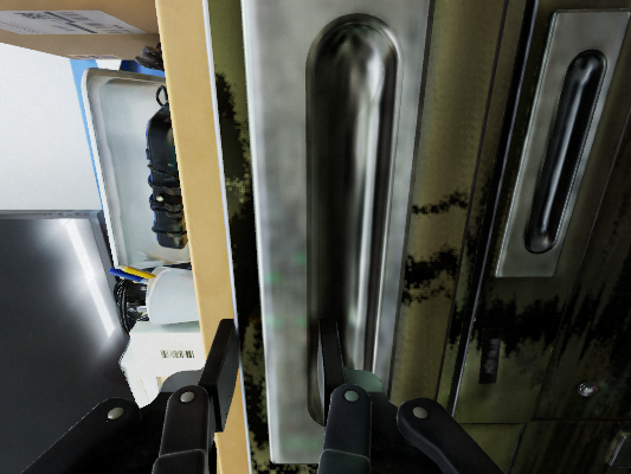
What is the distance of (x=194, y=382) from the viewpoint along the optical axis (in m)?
0.12

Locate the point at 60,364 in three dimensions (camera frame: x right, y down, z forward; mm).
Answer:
(-835, 417, 1207)

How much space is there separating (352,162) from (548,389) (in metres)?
0.40

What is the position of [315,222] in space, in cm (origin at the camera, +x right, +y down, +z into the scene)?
(0.0, -0.5, 13.5)

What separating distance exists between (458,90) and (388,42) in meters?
0.03

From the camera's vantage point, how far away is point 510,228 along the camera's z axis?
12.42 inches

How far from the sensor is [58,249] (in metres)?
1.00

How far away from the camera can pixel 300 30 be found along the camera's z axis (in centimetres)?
10.2

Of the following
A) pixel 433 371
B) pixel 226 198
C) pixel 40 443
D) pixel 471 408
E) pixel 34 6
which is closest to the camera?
pixel 226 198

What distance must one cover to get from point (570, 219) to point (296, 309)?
0.28 meters

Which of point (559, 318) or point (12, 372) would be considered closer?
point (559, 318)

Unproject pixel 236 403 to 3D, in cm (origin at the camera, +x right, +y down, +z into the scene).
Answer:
(-8.6, 18.0, 40.5)

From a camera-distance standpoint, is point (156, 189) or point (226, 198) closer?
point (226, 198)

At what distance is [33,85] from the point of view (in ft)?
3.39

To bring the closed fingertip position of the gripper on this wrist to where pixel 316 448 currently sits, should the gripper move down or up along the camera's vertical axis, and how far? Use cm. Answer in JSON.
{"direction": "down", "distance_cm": 5.2}

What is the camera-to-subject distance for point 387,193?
0.12 m

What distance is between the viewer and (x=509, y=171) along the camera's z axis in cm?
30.1

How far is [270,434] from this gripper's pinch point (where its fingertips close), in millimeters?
45

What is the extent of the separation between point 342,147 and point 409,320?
70mm

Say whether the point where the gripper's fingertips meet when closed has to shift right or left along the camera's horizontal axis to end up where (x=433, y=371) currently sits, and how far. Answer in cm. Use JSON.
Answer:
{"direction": "right", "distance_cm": 6.4}

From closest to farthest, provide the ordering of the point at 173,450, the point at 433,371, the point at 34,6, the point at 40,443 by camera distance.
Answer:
the point at 173,450 → the point at 433,371 → the point at 34,6 → the point at 40,443

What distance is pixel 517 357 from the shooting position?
0.38 m

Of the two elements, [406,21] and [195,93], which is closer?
[406,21]

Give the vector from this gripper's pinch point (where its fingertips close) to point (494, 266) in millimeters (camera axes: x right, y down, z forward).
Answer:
(171, -17, 178)

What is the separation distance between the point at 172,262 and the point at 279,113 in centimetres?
44.2

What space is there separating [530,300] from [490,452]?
0.686ft

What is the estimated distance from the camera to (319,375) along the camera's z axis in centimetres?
13.9
